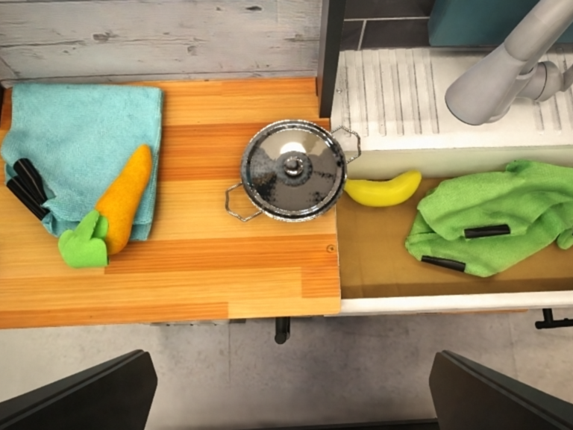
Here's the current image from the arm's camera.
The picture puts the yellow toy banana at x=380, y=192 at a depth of 51.2 centimeters.
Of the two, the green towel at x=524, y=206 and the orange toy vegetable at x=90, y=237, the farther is the green towel.
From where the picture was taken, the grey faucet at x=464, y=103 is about 30.9 centimeters away.
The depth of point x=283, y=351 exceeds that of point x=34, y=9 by 58.5 centimeters.
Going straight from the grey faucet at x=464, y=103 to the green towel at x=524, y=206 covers 25.9 centimeters.
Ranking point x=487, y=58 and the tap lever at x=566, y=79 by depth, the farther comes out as the tap lever at x=566, y=79.
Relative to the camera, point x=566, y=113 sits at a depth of 45.9 centimeters.
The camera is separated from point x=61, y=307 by 42.6 centimeters.
